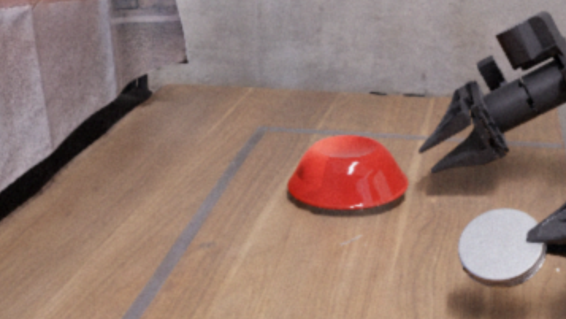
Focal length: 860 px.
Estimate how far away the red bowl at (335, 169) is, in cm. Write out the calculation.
True size ≈ 14.6 cm
Edges: (293, 172), (402, 172)
Size in the image = 402 − 293 = 109 px
Depth = focal length × true size / size in the image = 860 × 14.6 / 109 = 115.2 cm
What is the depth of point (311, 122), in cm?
145.9
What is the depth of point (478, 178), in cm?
122.4
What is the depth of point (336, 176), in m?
1.108
